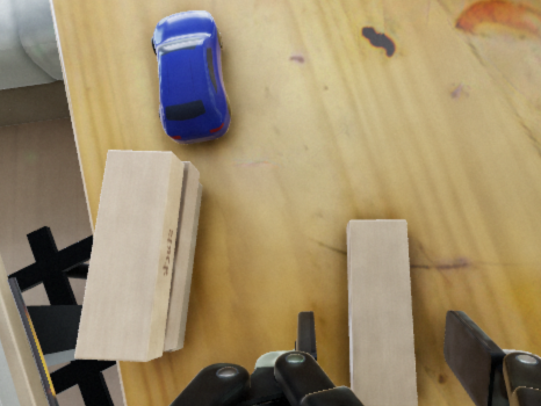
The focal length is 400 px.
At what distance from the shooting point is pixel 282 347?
177 mm

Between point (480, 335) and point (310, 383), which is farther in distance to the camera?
point (480, 335)

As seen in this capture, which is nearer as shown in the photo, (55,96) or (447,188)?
(447,188)

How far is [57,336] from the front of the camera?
0.600 m

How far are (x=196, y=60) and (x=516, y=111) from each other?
15.7 cm

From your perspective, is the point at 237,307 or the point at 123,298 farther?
the point at 237,307

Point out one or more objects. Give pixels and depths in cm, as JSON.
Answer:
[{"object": "toy blue car", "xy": [186, 113], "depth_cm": 18.8}, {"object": "wooden block", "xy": [377, 313], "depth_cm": 16.2}]

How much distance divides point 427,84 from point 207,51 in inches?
4.35

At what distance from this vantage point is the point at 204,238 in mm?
193

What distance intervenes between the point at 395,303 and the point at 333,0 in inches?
6.37

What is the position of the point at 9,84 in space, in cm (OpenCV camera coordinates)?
(-65.2, -29.9, 108.1)

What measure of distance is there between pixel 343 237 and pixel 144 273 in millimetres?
88

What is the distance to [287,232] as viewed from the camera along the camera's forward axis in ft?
0.621

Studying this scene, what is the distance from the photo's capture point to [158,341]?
0.486ft

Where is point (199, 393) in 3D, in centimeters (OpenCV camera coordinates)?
(-1.7, 4.7, 10.1)

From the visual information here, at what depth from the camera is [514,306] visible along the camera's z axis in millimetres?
170

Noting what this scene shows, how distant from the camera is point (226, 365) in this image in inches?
4.44

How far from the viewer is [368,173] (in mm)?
192
